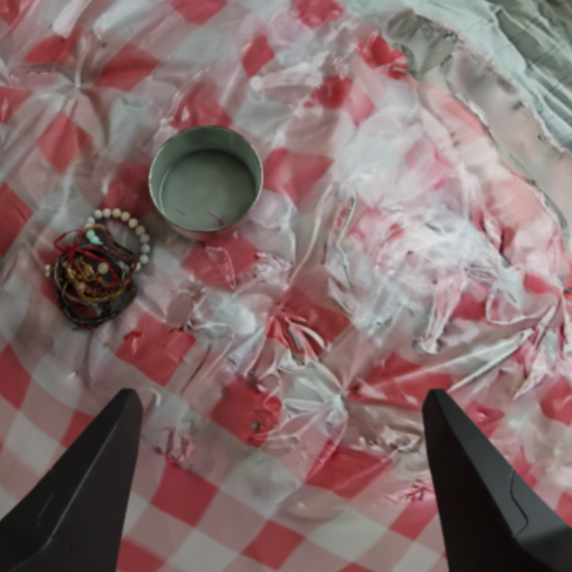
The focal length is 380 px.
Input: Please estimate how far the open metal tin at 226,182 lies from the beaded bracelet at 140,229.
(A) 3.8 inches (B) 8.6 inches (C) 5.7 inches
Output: A
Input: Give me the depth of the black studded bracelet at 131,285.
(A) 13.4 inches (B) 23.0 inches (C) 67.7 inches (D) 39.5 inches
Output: A
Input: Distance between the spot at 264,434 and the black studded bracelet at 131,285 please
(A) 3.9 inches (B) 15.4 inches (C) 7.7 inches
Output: C
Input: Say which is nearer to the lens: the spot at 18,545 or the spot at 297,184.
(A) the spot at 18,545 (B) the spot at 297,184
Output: A
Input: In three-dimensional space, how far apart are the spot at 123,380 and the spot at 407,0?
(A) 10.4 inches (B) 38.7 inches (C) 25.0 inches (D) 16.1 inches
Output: C
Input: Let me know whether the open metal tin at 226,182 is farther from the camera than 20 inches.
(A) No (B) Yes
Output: A
